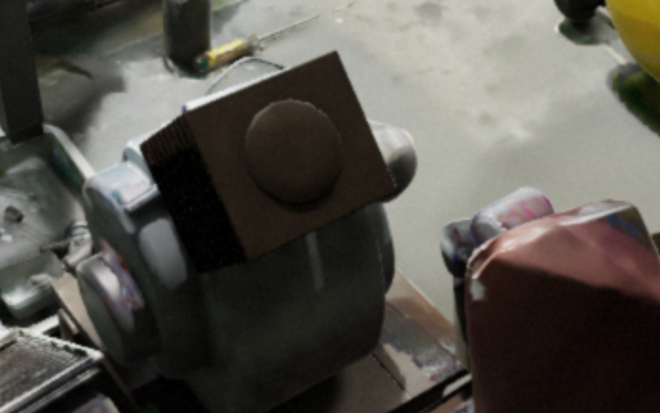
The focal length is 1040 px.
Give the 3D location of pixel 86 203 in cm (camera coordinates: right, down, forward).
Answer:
(-18.9, -0.2, 79.6)

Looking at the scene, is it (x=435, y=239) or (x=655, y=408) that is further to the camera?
(x=435, y=239)

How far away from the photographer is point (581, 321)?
727 mm

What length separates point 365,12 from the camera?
1427mm

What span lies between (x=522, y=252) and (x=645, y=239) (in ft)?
0.327

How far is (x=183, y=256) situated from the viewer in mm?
743

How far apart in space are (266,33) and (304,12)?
7.0 centimetres

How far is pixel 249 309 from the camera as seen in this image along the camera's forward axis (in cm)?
75.4

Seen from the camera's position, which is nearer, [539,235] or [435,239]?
[539,235]

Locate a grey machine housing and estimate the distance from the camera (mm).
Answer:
(285, 275), 765 mm

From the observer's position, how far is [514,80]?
1.360 meters

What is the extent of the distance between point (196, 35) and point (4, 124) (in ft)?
0.907

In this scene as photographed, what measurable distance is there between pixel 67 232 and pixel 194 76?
1.060ft

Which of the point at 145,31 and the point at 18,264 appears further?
the point at 145,31

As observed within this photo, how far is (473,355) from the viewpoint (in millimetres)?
756

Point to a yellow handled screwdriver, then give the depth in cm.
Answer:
[211,59], 130.6 cm

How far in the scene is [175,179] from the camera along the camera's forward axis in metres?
0.660

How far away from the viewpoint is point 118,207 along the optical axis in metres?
0.736

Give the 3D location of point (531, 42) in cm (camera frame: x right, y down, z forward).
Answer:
(26.7, -21.7, 141.6)
